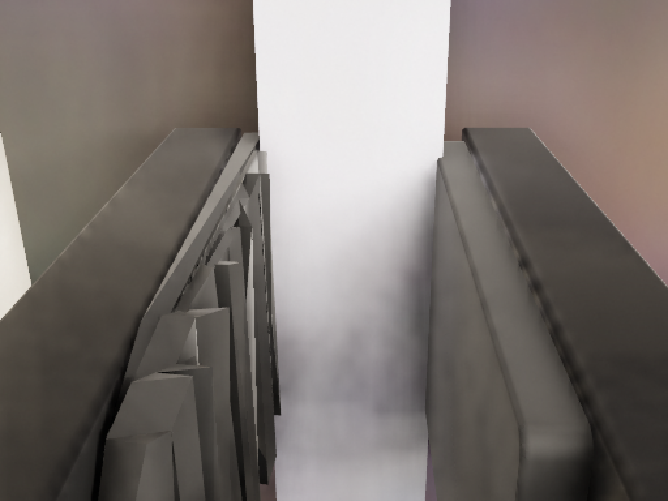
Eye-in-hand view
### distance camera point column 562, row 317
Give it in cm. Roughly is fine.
Around 4 cm.

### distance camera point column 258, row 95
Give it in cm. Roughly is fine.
Around 7 cm.

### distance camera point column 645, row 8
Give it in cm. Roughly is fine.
Around 9 cm.

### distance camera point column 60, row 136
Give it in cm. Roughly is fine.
Around 10 cm.

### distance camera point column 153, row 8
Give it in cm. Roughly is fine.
Around 9 cm.

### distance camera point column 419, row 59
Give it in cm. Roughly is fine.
Around 7 cm.

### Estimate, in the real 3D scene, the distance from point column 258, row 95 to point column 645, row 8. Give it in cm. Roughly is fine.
Around 5 cm.

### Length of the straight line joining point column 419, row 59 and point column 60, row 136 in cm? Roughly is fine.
Around 5 cm.

